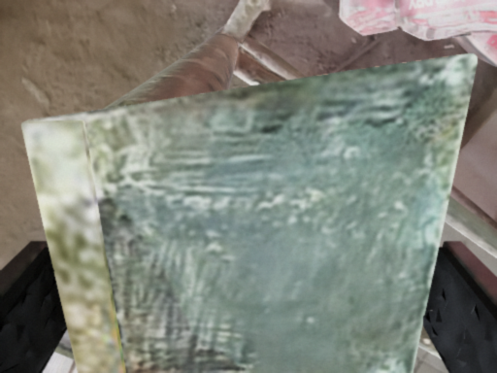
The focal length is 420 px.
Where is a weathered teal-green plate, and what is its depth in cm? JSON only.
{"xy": [223, 182], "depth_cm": 8.7}
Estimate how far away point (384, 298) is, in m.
0.099
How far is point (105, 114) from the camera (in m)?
0.081
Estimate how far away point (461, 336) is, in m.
0.084
